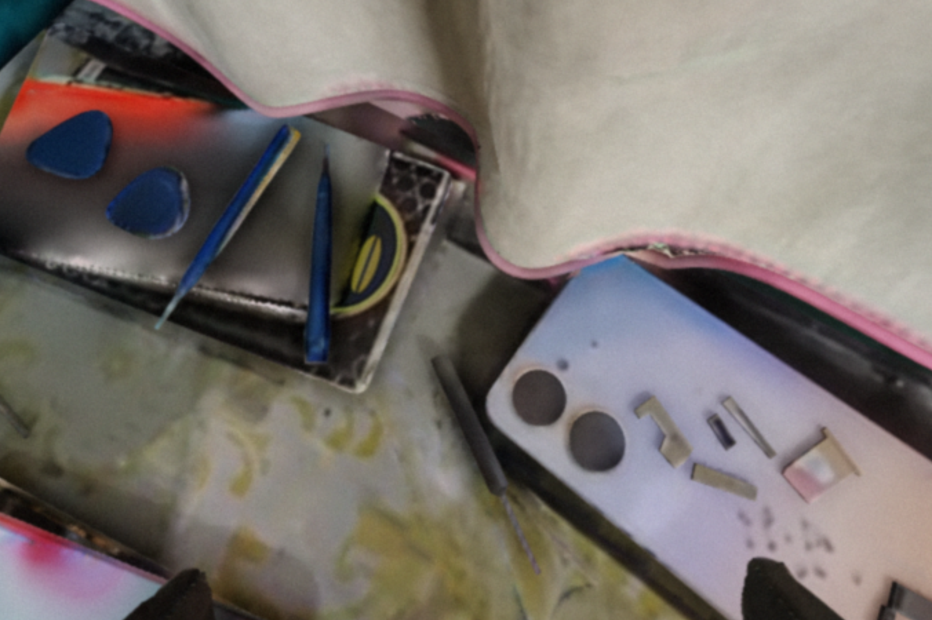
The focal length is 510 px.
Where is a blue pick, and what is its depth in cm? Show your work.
Position in the image: (139, 207)
Opposite edges: (128, 232), (184, 175)
Apparent span = √((184 - 128)² + (232 - 175)²) = 80 px
Actual span ≈ 3.0 cm
Distance = focal length × actual span / apparent span = 510 × 3.0 / 80 = 19.1 cm
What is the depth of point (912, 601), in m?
0.14
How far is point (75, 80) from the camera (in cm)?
22.3
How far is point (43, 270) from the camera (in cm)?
19.3
